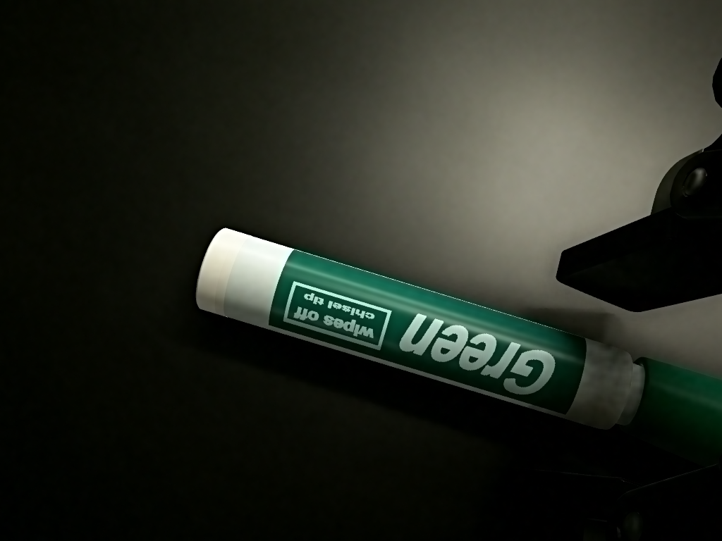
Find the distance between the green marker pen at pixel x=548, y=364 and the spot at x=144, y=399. approx. 8.7 centimetres
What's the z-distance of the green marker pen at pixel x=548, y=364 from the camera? approx. 15.1 centimetres
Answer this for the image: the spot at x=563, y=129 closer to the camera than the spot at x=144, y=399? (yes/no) no
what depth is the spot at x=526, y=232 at approx. 18.1 centimetres
